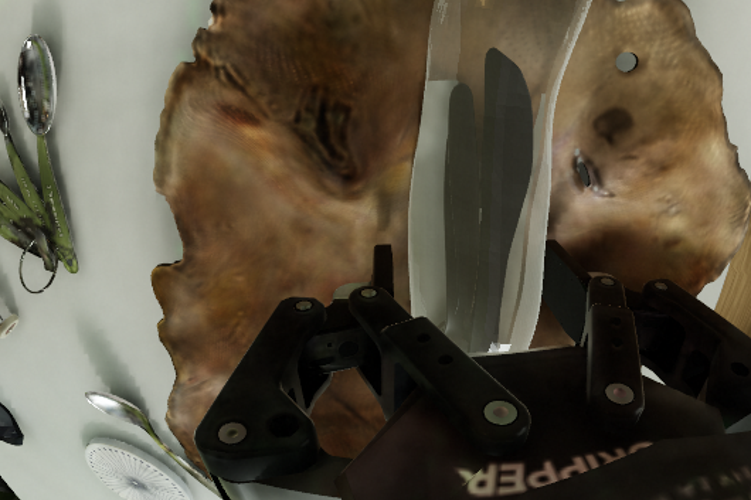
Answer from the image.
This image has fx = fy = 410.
the teaspoon at (99, 401) camera distance (inches): 8.0
jaw tip to the silver measuring spoons at (21, 231) distance (inches): 9.8
remaining gripper advance to the white round disc at (170, 492) (inches): 0.3
the spot at pixel (118, 405) offset from fingertips (inches; use signs: + is right and down and forward): -8.6, 4.8, 0.5
